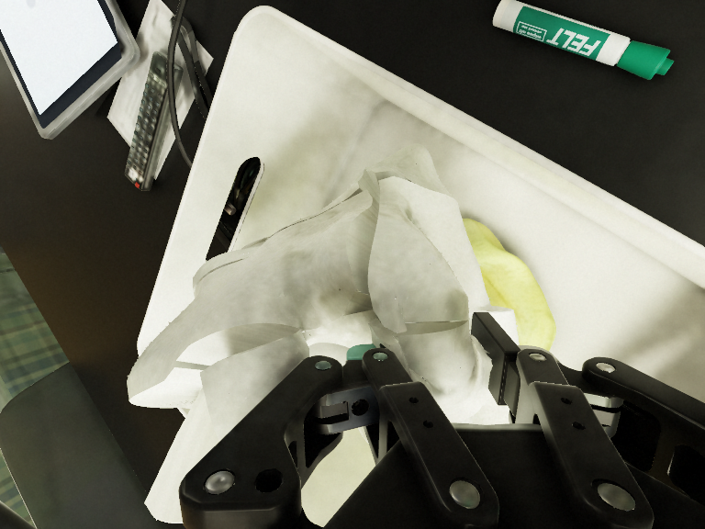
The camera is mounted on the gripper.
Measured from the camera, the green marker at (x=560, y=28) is 0.261 meters away.
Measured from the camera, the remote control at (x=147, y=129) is 0.491 meters away.
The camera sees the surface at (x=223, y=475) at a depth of 0.077 meters.
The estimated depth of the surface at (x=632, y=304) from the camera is 0.281 meters.
